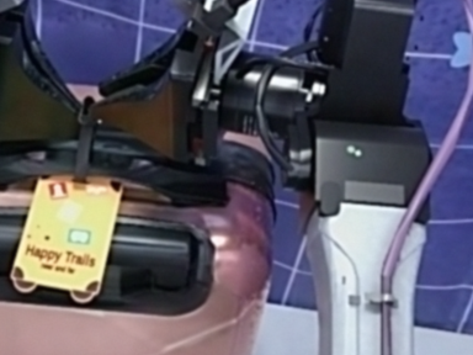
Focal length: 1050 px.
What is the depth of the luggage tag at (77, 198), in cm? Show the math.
Physical size ~ 6.6 cm
Edge pixels: (35, 188), (118, 209)
Size in the image = sqrt((118 - 35)**2 + (209 - 188)**2) = 86 px
Depth = focal length * physical size / size in the image = 1050 * 6.6 / 86 = 80.6 cm
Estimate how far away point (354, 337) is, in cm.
58.3
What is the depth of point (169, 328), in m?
0.845
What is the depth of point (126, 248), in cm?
79.5
